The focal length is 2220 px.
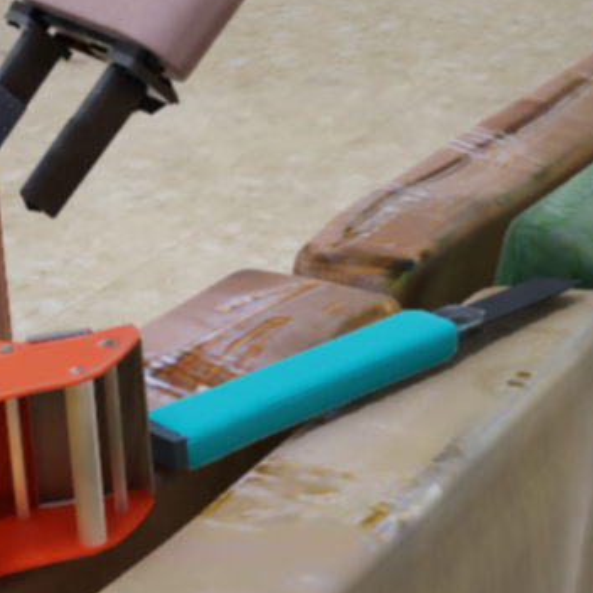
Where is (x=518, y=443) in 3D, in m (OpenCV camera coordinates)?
(0.079, 0.053, 0.794)

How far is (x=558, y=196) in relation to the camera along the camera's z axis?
940 millimetres

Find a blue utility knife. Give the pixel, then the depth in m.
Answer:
[410,339], 0.814 m

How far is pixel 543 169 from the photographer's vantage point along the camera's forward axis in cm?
106.3

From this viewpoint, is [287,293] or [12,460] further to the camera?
[287,293]

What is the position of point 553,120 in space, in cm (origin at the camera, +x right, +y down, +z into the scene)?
(12.9, -8.9, 112.4)

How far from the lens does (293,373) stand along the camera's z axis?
78.9 cm

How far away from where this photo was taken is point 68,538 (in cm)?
70.9

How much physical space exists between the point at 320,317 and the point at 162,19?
35.2 cm

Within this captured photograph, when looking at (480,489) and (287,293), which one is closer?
(480,489)

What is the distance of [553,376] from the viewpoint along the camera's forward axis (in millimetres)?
818

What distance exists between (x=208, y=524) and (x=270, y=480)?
0.114ft

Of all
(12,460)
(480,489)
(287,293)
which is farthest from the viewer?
(287,293)

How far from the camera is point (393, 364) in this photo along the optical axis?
808 millimetres

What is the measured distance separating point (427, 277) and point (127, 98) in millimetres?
303

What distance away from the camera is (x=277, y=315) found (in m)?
0.87

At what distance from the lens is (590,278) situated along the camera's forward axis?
900 mm

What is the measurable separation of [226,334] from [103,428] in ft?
0.43
